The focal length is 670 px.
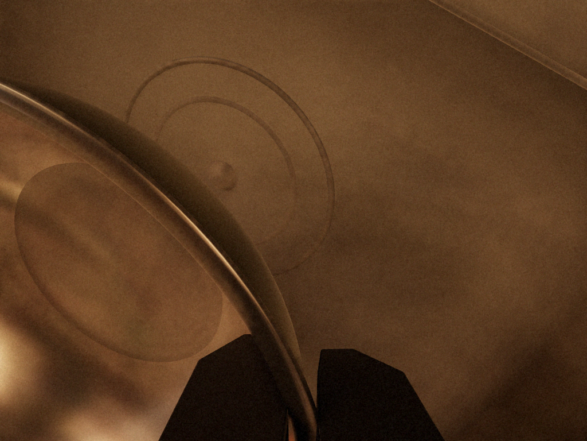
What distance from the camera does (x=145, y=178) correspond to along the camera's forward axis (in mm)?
66

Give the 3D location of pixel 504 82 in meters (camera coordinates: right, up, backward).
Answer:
(0.039, 0.025, -0.123)

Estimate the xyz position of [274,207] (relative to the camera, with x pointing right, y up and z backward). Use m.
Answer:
(-0.004, 0.003, -0.160)

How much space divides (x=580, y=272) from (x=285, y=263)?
68 mm

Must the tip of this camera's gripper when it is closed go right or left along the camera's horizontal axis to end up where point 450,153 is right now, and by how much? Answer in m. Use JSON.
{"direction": "right", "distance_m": 0.030}

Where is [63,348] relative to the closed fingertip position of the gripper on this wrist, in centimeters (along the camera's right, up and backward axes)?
(-4.8, -0.2, -3.7)

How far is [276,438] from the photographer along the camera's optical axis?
0.235ft

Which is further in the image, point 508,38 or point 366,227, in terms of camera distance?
point 366,227

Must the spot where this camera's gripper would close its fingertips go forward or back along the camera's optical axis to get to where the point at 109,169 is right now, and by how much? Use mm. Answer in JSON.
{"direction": "back", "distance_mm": 30}

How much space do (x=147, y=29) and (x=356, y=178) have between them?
0.058 metres

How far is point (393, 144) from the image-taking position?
0.139 m

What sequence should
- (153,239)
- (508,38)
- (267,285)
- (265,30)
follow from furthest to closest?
1. (265,30)
2. (153,239)
3. (267,285)
4. (508,38)

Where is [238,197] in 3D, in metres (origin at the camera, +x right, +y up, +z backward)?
(-0.014, 0.006, -0.163)

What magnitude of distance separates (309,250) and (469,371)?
1.88 inches

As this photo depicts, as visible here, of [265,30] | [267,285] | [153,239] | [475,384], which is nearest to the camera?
[267,285]

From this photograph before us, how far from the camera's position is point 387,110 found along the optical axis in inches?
5.34

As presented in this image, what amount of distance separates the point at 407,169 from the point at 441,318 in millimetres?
38

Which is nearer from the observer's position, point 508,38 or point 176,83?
point 508,38

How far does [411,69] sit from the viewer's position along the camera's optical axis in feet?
0.424

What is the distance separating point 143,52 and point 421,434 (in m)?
0.113

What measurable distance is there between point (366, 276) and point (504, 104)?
0.175ft

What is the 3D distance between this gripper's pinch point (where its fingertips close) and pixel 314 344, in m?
0.081

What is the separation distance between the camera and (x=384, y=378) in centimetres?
8.4

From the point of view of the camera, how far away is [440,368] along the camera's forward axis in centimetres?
16.3

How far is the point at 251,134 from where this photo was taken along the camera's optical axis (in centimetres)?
15.2

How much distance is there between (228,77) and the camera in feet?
0.484

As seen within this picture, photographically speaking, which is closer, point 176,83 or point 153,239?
point 153,239
